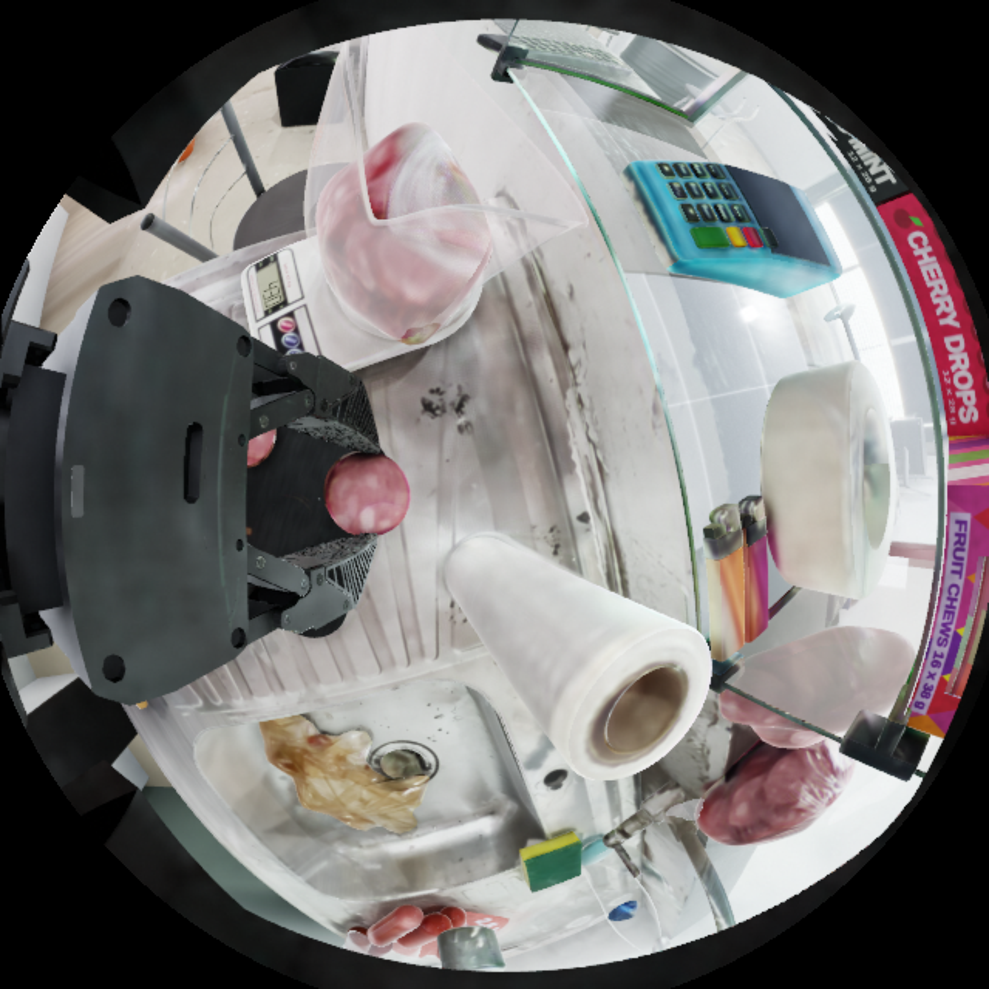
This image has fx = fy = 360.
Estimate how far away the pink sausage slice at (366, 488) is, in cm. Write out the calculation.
Real size ≈ 4.5 cm
Edge pixels: (364, 533), (369, 452)
Size in pixels = √((369 − 364)² + (533 − 452)²) = 81 px
Depth = focal length × real size ÷ size in pixels = 360 × 4.5 ÷ 81 = 20.0 cm
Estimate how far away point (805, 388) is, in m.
0.142
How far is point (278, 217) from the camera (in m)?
0.433
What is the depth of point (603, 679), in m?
0.091
